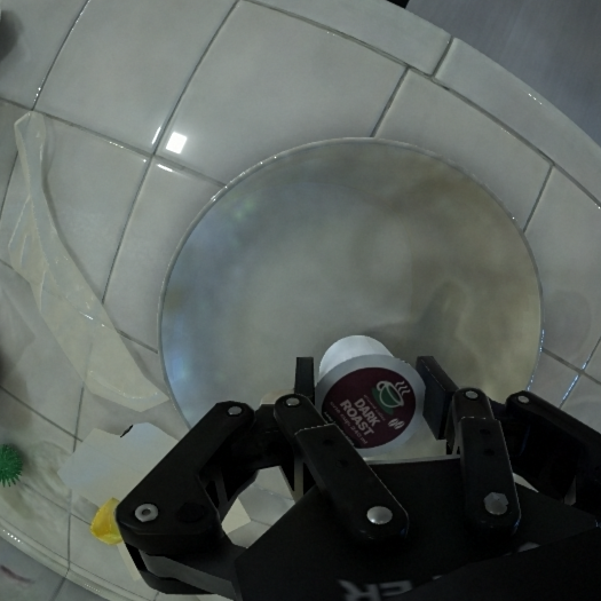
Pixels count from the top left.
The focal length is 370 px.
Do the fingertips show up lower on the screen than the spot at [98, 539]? No.
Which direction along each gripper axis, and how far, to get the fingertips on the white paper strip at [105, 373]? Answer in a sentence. The gripper should go 6.5 inches left, 1.2 inches down and 2.3 inches forward.
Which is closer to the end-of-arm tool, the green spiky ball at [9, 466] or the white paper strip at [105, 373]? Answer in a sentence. Checking the green spiky ball at [9, 466] against the white paper strip at [105, 373], the one nearer my gripper is the white paper strip.
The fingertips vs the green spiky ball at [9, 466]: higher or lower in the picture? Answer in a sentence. In the picture, the fingertips appear higher than the green spiky ball at [9, 466].
